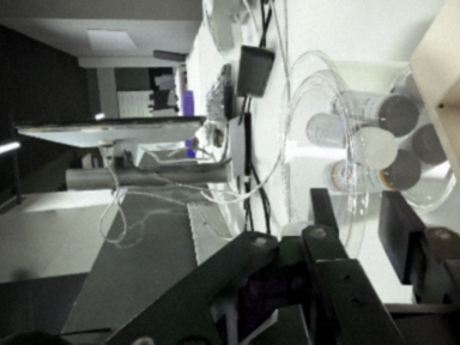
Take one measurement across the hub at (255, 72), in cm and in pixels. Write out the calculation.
Real size ≈ 5.2 cm
Edge pixels: (237, 70), (270, 74)
Size in the image = √((270 - 237)² + (74 - 70)²) = 33 px
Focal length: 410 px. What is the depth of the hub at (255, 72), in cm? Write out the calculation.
Distance from the camera = focal length × real size / size in the image = 410 × 5.2 / 33 = 64.6 cm
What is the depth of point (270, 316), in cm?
12.3
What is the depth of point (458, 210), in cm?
23.3
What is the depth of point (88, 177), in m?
1.022
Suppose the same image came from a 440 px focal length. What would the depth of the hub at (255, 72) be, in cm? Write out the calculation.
Distance from the camera = focal length × real size / size in the image = 440 × 5.2 / 33 = 69.3 cm
